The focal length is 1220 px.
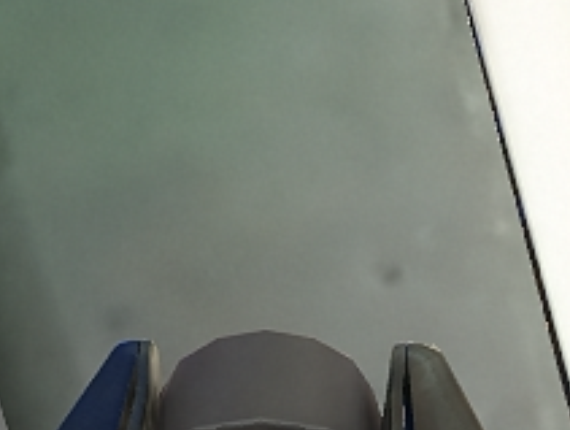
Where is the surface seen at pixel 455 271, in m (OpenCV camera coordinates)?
(0.031, 0.010, 0.218)

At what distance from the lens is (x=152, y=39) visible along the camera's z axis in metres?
0.21

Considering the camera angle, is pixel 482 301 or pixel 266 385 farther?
pixel 482 301

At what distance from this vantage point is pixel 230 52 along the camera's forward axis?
21.2 centimetres

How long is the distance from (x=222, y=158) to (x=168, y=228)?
16 mm

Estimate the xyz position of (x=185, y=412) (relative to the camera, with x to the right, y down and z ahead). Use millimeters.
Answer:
(-8, 15, 96)

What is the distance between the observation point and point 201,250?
219 mm

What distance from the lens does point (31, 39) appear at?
0.21m

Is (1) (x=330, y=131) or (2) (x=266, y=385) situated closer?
(2) (x=266, y=385)

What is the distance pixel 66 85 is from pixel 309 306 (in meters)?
0.06

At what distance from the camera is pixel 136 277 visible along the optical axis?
0.723 feet

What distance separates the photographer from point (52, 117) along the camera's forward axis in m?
0.21

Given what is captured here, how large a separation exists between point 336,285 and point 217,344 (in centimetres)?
11.9

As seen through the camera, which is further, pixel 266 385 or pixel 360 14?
pixel 360 14

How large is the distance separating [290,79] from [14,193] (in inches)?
2.10

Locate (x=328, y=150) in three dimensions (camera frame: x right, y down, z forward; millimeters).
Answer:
(8, -11, 215)

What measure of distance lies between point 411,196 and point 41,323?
0.232 feet

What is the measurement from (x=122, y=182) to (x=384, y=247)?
0.05 m

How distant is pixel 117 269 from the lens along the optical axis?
0.22 metres

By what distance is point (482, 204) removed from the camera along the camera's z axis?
0.709 feet

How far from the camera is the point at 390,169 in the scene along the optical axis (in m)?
0.21
